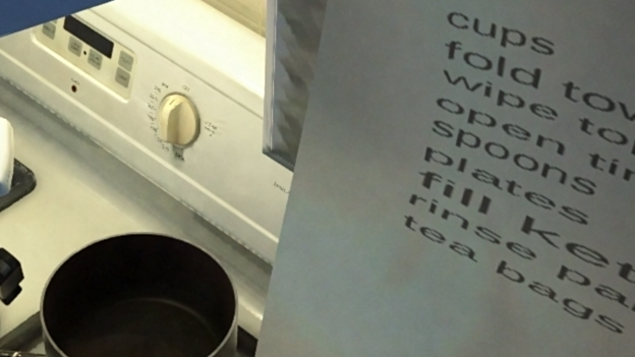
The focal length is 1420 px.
What distance separates point (76,303) from the camera?
139.1 cm
What distance is there between point (482,319) and point (518,2)?
21.4 cm
How do point (557,38) and point (482,319) compare, which is closer to the camera?
point (557,38)
depth from camera for point (219,160)
135.3 cm
At what distance from the camera does point (518,2) appear?
70.2 cm
What is the Euclidean distance between point (76,303) and point (545,198)?
73.6 cm
Please tell me the depth of point (545,198) as seen from the camera.
75.8 cm
